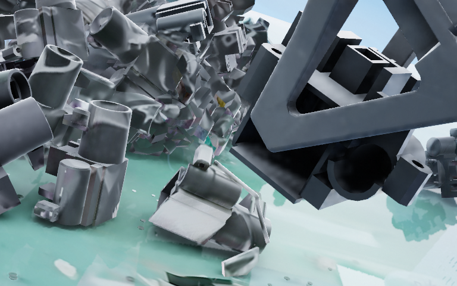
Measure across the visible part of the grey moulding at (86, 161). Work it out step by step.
True size ≈ 7.6 cm
Edge pixels: (72, 225), (100, 100)
Apparent size = sqrt((100 - 72)^2 + (225 - 100)^2) = 128 px
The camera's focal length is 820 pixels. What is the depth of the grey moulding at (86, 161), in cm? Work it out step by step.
Distance from the camera = focal length * true size / apparent size = 820 * 7.6 / 128 = 48.7 cm
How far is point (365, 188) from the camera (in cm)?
25.6
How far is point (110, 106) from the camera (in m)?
0.49
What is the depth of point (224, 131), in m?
0.62
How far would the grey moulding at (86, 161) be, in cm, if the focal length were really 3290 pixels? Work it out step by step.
Distance from the camera = focal length * true size / apparent size = 3290 * 7.6 / 128 = 195.3 cm
